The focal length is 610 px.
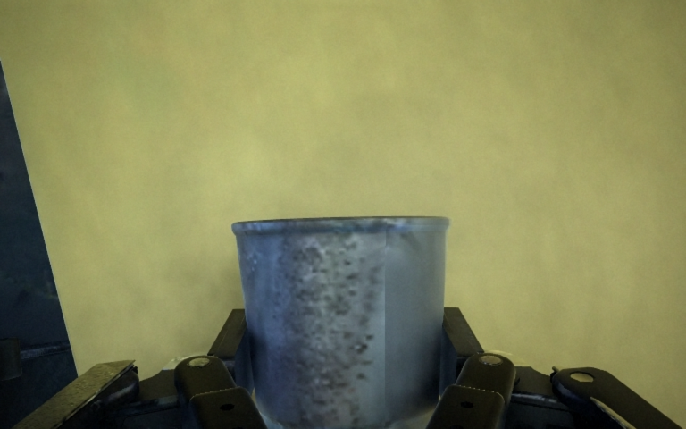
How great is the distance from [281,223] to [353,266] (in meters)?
0.021

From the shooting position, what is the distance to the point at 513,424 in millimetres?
139

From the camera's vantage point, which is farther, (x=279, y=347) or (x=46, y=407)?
(x=279, y=347)

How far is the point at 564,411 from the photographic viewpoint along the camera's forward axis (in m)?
0.135

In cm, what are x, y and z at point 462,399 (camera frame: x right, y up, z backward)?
(2.3, -3.6, -11.8)

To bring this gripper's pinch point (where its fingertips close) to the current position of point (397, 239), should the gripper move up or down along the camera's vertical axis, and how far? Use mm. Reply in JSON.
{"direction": "up", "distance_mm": 32}

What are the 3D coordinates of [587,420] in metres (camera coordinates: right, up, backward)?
(0.054, -0.045, -0.134)

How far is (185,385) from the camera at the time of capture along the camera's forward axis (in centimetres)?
13.3

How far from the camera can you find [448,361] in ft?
0.527

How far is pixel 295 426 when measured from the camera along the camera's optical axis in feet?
0.514

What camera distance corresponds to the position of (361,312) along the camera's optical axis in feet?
0.496

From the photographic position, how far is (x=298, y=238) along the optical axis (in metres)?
0.152

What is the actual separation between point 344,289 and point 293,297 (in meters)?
0.013

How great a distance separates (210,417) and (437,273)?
0.247ft

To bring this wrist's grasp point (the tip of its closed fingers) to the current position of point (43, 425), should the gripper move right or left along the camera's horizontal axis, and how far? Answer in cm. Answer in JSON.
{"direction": "left", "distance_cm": 5.7}

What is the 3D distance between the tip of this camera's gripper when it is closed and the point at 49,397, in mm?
575

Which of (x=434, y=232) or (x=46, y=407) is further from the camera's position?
(x=434, y=232)

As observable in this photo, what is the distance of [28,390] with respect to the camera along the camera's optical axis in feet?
2.006

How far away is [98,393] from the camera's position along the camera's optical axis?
129 millimetres

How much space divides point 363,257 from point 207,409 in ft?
0.176

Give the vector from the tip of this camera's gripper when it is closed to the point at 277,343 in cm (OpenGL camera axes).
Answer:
(-1.8, 0.5, 3.7)

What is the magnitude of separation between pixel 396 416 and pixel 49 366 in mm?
626

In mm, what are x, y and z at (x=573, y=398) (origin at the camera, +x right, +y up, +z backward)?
(49, -40, -131)

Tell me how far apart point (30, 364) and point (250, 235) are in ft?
1.894
